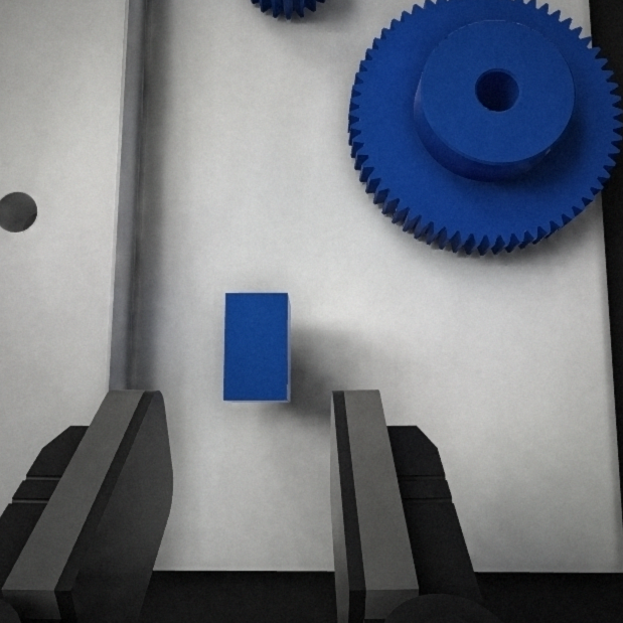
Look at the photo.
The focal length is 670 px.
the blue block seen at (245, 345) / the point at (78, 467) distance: 2.1 inches
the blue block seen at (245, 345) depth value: 5.1 inches
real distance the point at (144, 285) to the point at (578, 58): 4.5 inches
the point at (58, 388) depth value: 5.5 inches
